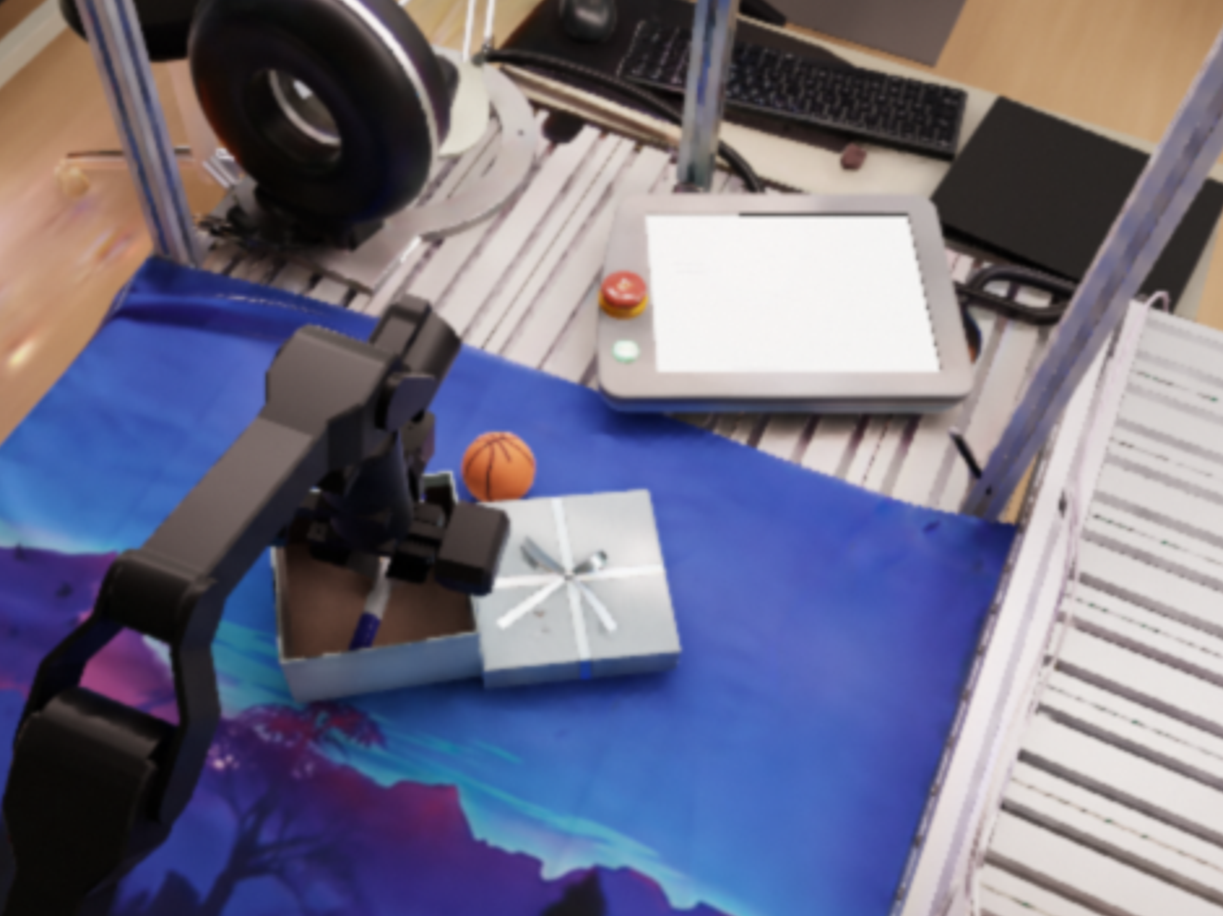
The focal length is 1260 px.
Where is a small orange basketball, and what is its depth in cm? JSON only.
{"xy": [493, 474], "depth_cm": 101.3}
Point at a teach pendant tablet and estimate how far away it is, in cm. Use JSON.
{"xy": [742, 279], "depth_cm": 114.2}
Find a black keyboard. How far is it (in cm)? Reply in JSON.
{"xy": [792, 81], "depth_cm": 133.0}
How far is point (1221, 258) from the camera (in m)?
2.272
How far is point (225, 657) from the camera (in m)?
0.977
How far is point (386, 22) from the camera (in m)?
1.037
